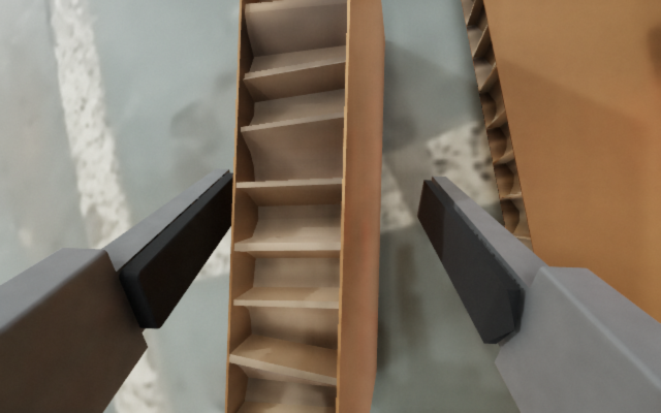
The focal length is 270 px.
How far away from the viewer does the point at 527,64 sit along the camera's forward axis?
0.106 metres

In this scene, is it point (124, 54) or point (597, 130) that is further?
point (124, 54)

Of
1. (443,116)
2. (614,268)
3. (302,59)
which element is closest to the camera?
(302,59)

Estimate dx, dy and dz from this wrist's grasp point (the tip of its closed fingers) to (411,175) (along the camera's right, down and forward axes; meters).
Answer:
(0.043, -0.013, 0.059)

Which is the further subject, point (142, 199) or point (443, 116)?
point (142, 199)

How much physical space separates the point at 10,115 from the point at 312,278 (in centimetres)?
32.2

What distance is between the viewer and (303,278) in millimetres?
66

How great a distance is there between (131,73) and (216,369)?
211mm

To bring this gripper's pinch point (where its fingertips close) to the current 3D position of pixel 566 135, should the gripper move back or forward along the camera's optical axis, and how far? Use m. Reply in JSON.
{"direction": "forward", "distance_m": 0.020}

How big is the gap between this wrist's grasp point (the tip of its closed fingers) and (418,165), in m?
0.077

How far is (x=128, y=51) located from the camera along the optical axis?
19.4 centimetres

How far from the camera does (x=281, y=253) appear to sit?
0.065 m

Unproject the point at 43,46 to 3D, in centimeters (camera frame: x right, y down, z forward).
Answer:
(-23.1, -12.9, 21.8)

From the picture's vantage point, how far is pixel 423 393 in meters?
0.138

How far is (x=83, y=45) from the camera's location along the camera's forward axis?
20.6 centimetres

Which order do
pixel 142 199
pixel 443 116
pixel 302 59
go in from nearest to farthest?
pixel 302 59 < pixel 443 116 < pixel 142 199

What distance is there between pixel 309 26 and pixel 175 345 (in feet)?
0.661

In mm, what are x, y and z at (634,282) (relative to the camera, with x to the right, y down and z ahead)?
(108, 27, 96)

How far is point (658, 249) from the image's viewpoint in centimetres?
9.5

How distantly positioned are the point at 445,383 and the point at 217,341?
133mm

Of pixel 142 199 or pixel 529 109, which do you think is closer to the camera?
pixel 529 109

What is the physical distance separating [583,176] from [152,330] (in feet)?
0.817

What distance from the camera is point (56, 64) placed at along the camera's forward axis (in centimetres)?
21.3

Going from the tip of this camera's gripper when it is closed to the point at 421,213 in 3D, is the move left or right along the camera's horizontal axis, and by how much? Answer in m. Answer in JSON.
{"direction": "right", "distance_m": 0.027}

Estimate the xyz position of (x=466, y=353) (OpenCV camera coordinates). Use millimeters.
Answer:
(67, 73, 133)

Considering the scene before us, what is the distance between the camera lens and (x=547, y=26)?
0.344ft

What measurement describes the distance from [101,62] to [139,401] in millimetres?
244
